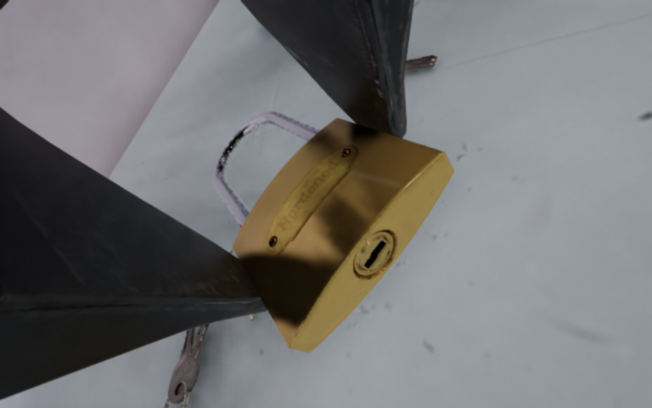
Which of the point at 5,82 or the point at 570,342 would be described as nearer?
the point at 570,342

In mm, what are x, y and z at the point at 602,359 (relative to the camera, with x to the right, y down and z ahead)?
(72, 41, 77)

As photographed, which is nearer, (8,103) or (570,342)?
(570,342)

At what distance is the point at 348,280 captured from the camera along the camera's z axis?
0.223 feet

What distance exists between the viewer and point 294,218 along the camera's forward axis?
8.1 cm

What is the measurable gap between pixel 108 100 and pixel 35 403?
44.6 cm

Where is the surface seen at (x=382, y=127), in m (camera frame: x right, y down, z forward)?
(0.016, -0.022, 0.085)

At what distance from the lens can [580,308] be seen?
0.084 metres

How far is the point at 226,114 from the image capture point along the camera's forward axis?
31.0 centimetres

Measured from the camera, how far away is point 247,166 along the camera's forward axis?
0.233 meters

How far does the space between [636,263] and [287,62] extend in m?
0.277

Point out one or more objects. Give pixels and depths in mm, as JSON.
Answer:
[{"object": "brass padlock", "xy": [324, 266], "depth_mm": 67}, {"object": "silver keys", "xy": [413, 64], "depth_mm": 170}]

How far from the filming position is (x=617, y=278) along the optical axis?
0.082m

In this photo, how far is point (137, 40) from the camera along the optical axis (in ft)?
1.782

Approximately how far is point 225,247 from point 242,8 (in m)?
0.452

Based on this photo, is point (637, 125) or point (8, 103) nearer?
point (637, 125)

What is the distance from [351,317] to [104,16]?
65.5cm

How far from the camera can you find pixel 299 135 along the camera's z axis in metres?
0.115
